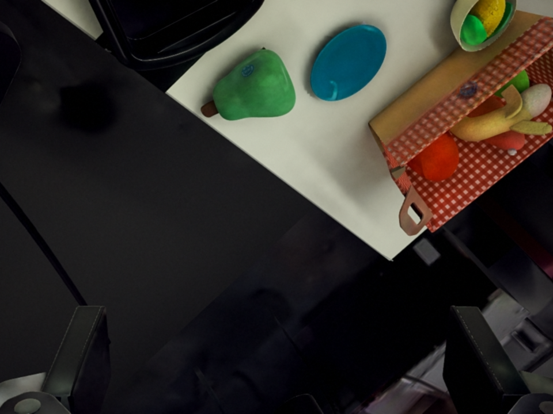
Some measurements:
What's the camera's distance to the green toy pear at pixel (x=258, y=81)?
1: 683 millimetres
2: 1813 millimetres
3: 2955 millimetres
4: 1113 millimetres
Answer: 1
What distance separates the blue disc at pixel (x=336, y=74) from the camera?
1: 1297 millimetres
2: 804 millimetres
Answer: 2
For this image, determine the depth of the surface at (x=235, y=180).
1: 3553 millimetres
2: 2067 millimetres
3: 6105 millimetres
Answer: 2
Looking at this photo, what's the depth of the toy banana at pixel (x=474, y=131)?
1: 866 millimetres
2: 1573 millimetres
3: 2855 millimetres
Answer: 1
